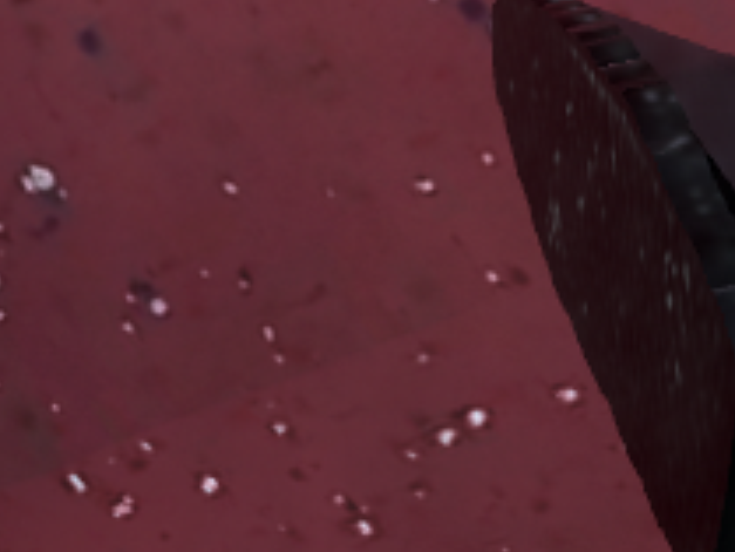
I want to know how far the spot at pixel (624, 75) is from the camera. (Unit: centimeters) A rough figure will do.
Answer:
That's 10 cm.
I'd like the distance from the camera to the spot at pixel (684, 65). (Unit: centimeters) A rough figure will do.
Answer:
The depth is 10 cm.
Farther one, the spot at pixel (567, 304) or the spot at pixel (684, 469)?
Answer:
My answer is the spot at pixel (567, 304).
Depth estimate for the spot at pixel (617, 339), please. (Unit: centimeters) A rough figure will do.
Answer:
Approximately 10 cm.
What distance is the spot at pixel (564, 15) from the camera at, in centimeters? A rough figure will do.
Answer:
Its depth is about 11 cm.
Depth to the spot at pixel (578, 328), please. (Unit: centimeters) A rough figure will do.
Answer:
Around 11 cm.
